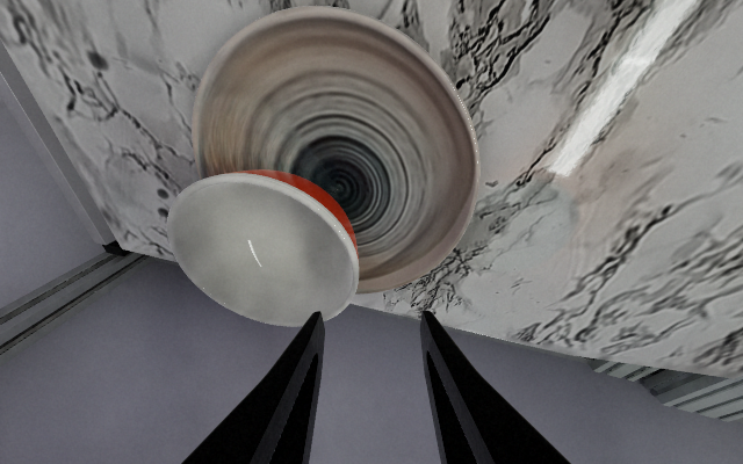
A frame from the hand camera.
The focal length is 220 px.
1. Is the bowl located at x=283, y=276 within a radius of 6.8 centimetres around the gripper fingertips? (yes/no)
no
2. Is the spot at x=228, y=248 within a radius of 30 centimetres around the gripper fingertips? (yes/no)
yes
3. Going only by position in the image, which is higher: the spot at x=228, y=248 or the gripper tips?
the spot at x=228, y=248
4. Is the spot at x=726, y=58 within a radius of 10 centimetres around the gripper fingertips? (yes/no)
no
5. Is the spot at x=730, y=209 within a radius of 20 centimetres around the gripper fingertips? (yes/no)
no
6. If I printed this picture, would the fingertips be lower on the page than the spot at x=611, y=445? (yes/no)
no
